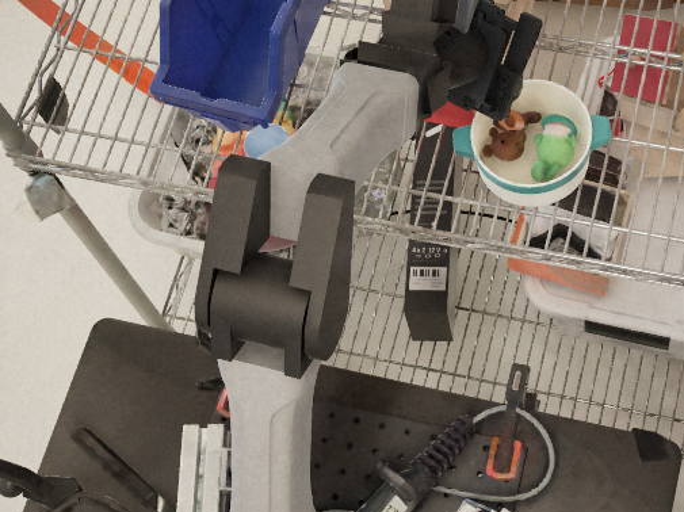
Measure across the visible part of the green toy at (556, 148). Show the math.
True span ≈ 3.9 cm
Opposite edges: (536, 146), (574, 150)
Span in pixels = √((574 − 536)² + (150 − 146)²) = 38 px
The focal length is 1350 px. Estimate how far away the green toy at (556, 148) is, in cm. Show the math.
Distance = focal length × true span ÷ span in pixels = 1350 × 3.9 ÷ 38 = 138.6 cm
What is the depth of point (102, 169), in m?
1.49
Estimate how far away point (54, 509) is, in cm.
130.3
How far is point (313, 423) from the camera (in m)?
1.30
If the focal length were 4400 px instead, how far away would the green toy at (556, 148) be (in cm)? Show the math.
Distance = focal length × true span ÷ span in pixels = 4400 × 3.9 ÷ 38 = 451.6 cm
